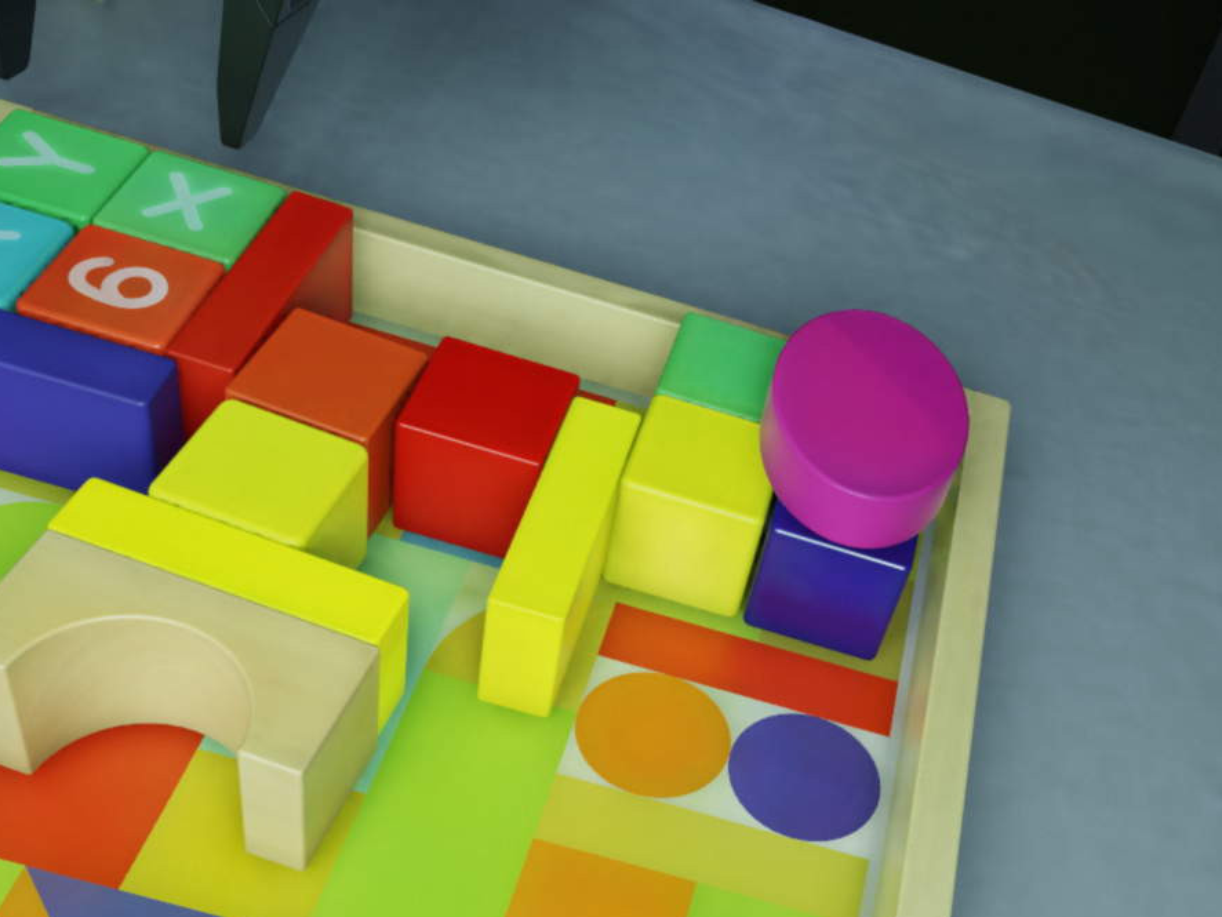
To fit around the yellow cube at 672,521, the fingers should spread 1.1 inches.
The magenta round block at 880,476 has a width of 1.6 inches.
